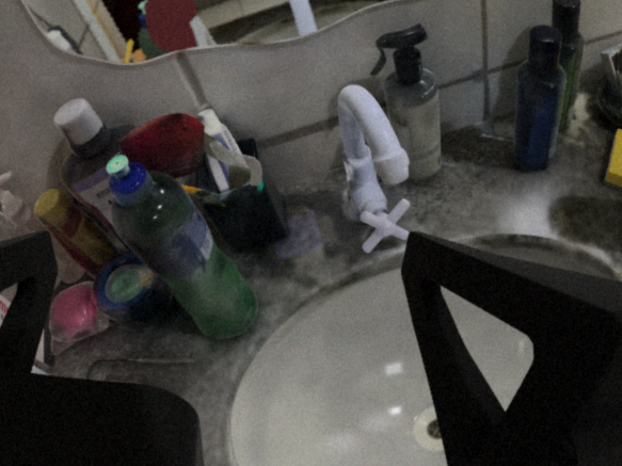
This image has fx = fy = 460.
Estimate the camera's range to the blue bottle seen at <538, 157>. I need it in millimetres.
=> 430 mm
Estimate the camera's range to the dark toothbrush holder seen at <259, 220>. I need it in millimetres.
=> 443 mm
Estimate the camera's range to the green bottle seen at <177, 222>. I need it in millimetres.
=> 299 mm
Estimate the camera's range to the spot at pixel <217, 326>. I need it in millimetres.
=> 402 mm
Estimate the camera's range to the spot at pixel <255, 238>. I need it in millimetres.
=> 464 mm
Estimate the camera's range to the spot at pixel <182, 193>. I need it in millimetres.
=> 306 mm
